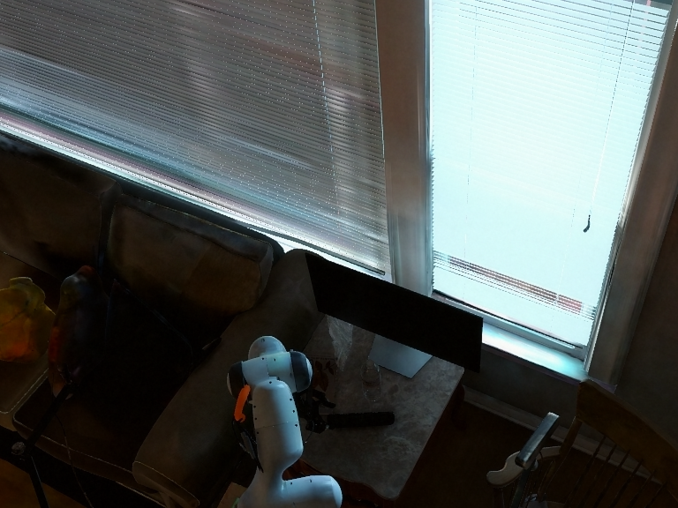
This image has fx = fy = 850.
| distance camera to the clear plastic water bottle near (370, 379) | 2.8m. |
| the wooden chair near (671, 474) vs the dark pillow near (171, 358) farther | The dark pillow. |
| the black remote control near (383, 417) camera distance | 2.8m. |
